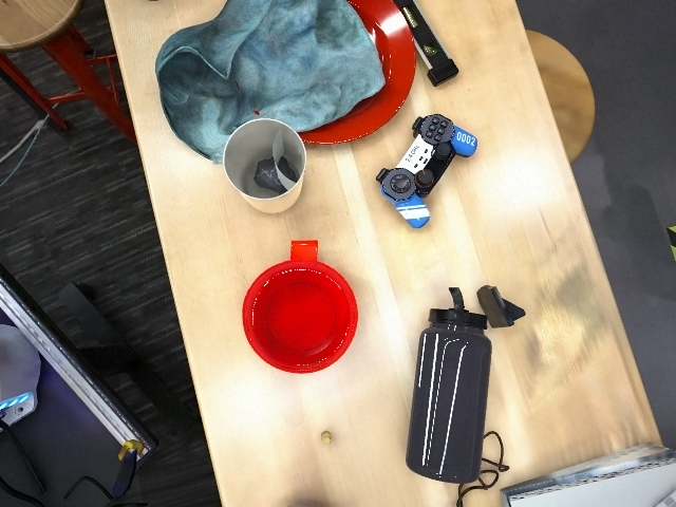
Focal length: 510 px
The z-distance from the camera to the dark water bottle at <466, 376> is sixty-one centimetres.
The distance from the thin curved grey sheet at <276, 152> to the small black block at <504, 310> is thirty-five centimetres.
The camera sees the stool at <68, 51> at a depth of one hundred fourteen centimetres.
